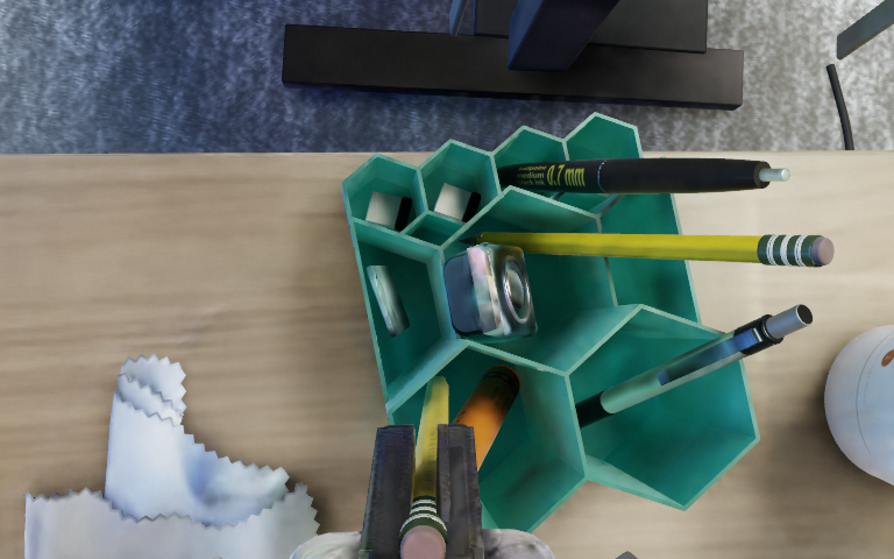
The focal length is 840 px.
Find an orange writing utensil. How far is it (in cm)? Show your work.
Position in the image: (498, 400)
Edges: (464, 404), (502, 423)
Size in the image = √((502 - 464)² + (423 - 404)²) = 42 px
True size ≈ 1.4 cm
Depth = focal length · true size / size in the image = 840 · 1.4 / 42 = 28.0 cm
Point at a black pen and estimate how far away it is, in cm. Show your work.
Position in the image: (673, 178)
Edges: (643, 158), (643, 194)
Size in the image = 194 - 158 = 36 px
True size ≈ 1.0 cm
Depth = focal length · true size / size in the image = 840 · 1.0 / 36 = 23.3 cm
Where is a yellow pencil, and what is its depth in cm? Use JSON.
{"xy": [799, 250], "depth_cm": 20.4}
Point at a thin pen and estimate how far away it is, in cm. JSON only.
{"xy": [729, 348], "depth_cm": 23.2}
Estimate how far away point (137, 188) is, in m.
0.316
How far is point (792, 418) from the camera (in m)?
0.333
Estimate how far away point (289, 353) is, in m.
0.318
